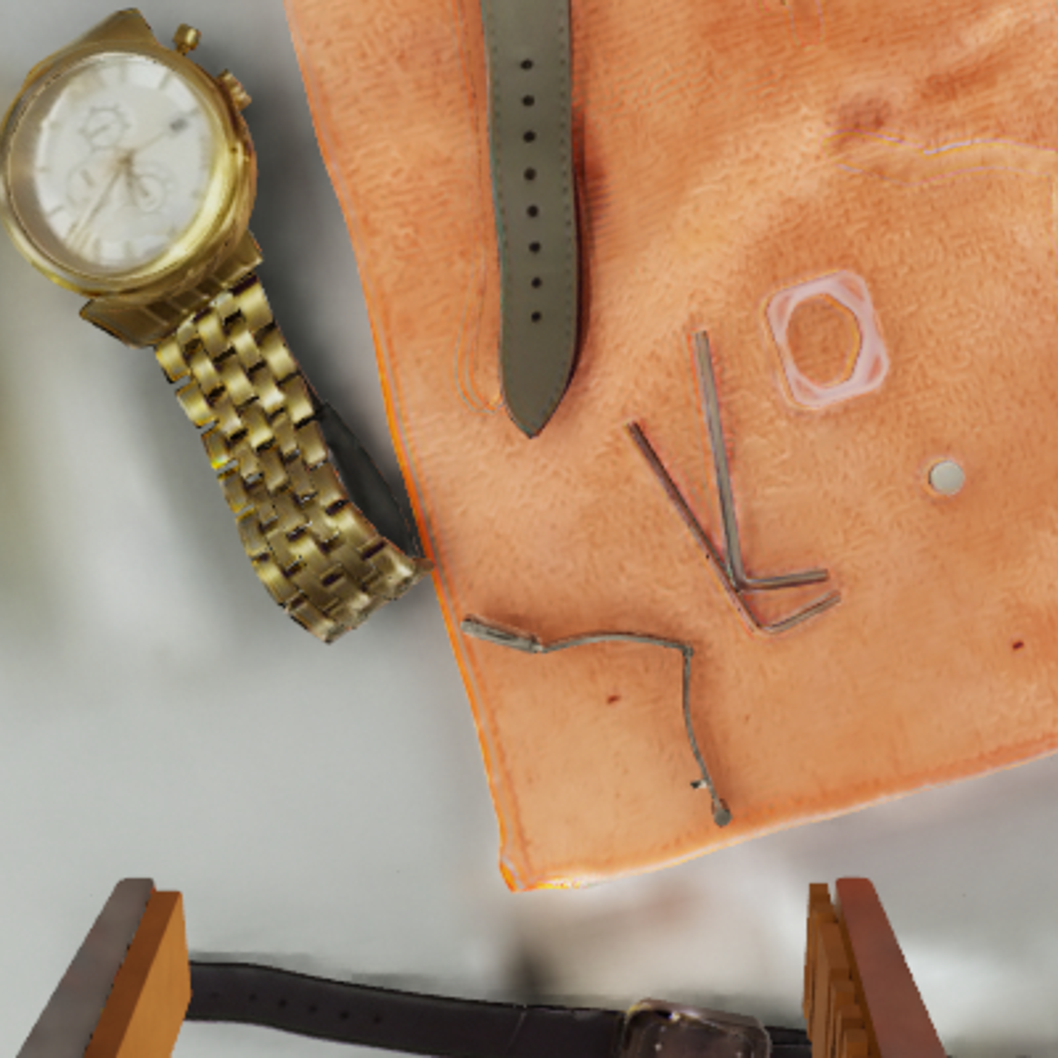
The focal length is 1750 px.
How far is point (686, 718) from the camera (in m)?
0.33
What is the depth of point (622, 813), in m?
0.34
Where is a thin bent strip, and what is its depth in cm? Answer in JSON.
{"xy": [469, 622], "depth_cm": 32.7}
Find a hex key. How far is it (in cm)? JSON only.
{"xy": [710, 413], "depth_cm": 32.8}
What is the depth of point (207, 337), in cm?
32.0
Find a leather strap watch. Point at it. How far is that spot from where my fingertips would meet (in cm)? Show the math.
Where the fingertips would meet: at (495, 941), depth ≈ 19.3 cm
Leather strap watch: at (532, 226), depth ≈ 32.5 cm
Forward = object depth − fingertip depth = 32.5 − 19.3 = 13.2 cm
Right of the fingertips ≈ 0.1 cm
Down from the fingertips ≈ -10.2 cm
Straight-line distance = √(forward² + right² + down²) = √(13.2² + 0.1² + (-10.2)²) = 16.7 cm
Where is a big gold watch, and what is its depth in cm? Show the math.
Position in the image: (175, 249)
Edge pixels: (47, 55), (425, 573)
Apparent size = √((425 − 47)² + (573 − 55)²) = 641 px
True size ≈ 11.5 cm
Depth = focal length × true size ÷ apparent size = 1750 × 11.5 ÷ 641 = 31.4 cm
